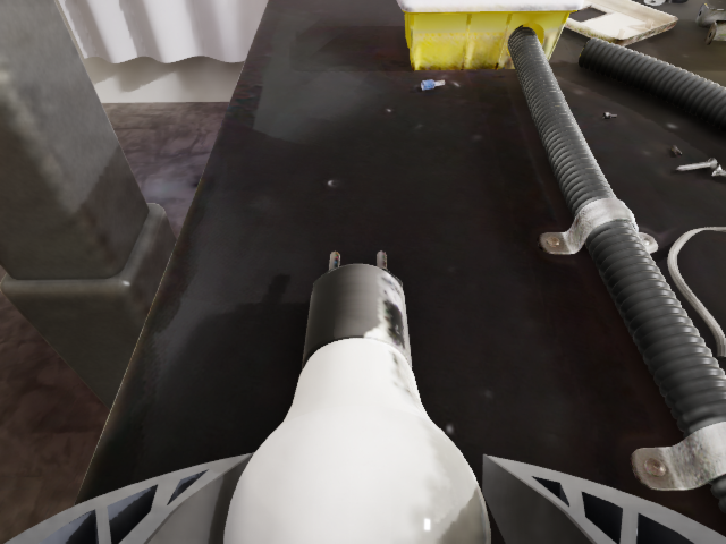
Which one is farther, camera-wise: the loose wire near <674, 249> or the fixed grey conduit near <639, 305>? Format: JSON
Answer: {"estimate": "loose wire"}
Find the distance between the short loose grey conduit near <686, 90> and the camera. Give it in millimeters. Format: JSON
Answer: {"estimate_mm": 281}
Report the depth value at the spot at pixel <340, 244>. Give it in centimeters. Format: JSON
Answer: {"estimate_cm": 22}
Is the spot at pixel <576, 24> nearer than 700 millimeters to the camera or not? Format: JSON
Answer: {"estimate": true}
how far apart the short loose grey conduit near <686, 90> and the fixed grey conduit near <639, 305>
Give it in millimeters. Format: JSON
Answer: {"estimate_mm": 187}
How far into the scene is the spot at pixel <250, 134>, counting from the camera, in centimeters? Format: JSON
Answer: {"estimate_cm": 28}
